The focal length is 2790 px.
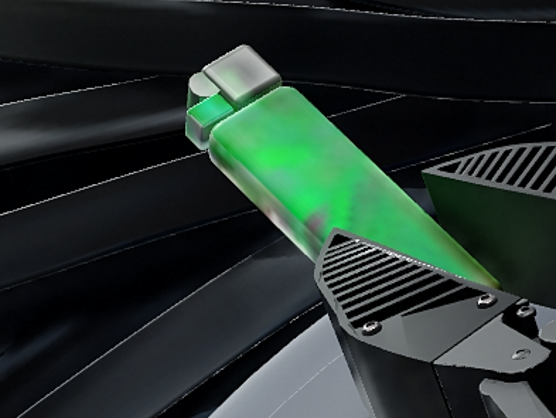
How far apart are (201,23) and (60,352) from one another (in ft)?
0.299

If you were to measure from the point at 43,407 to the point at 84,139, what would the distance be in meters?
0.071

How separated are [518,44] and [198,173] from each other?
0.090 meters

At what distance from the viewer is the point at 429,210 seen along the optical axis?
738mm

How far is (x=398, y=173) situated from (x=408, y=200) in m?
0.183

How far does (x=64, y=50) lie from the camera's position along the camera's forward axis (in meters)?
0.718

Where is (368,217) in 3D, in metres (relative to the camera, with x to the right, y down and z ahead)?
(0.018, 0.002, 0.555)

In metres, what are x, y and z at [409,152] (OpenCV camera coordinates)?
(0.034, -0.015, 0.722)

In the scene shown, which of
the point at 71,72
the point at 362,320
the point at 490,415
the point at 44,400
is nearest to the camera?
the point at 490,415

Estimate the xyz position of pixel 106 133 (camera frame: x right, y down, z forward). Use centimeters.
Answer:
(-4.4, -1.9, 71.0)

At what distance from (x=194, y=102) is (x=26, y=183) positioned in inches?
5.94

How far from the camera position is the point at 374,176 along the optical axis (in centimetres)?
56.1

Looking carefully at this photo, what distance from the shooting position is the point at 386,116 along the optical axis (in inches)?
28.60

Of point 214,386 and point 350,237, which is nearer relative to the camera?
point 350,237

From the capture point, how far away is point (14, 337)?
70.2 cm

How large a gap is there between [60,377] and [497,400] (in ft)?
0.805

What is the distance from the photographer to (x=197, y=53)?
2.329 ft

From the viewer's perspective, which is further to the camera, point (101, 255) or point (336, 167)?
point (101, 255)

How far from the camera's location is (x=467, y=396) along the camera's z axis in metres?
0.482

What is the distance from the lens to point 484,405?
1.576 ft

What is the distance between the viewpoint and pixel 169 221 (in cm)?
70.0

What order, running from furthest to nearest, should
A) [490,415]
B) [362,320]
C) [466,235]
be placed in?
[466,235] > [362,320] > [490,415]

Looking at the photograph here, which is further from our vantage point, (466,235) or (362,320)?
(466,235)
